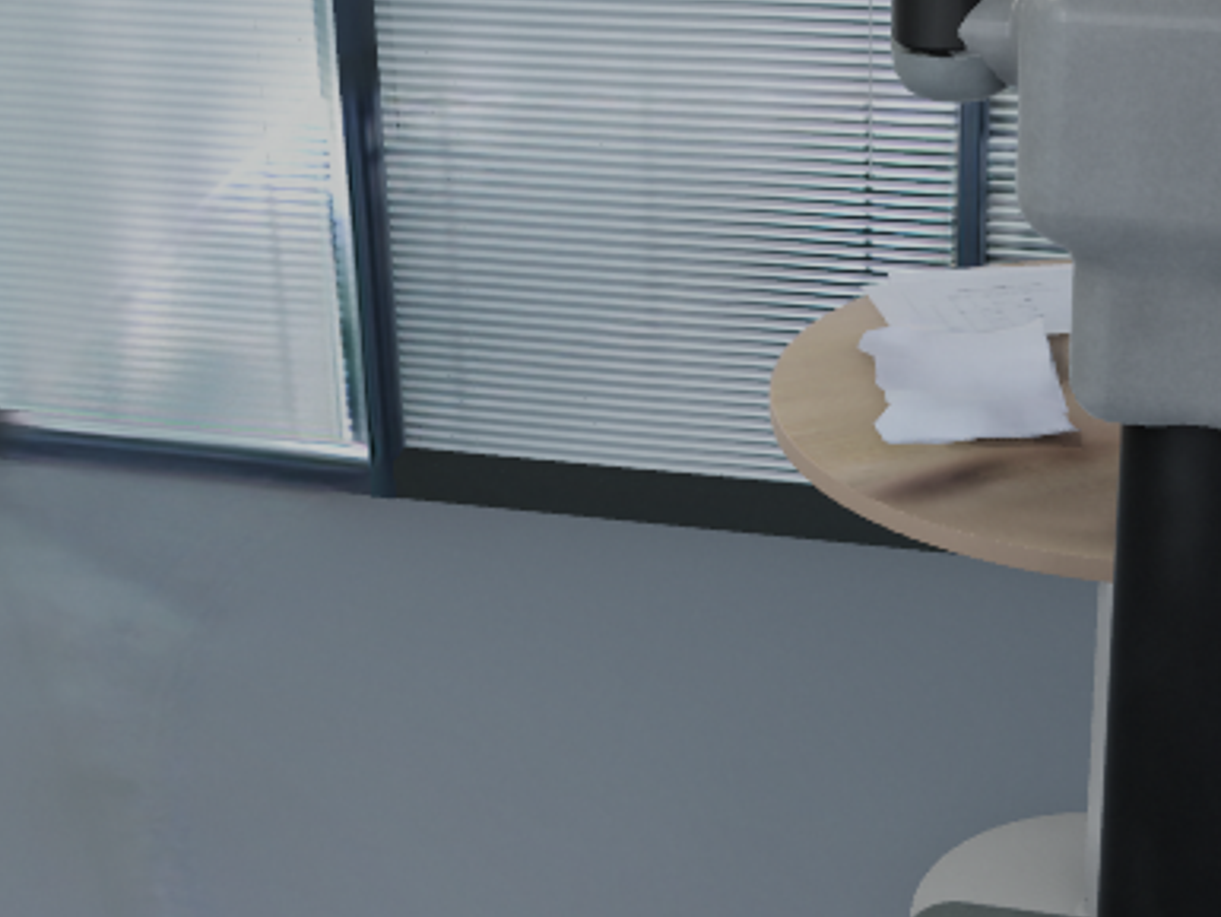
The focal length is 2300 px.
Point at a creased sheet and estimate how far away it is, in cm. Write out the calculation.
Position in the image: (949, 376)
Endpoints: (879, 385), (1052, 374)
Apparent size = sqrt((1052 - 879)**2 + (385 - 374)**2) = 173 px
Actual size ~ 19.6 cm
Depth = focal length * actual size / apparent size = 2300 * 19.6 / 173 = 260.6 cm
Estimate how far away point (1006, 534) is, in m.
2.248
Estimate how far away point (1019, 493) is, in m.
2.331
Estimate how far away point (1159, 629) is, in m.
1.937
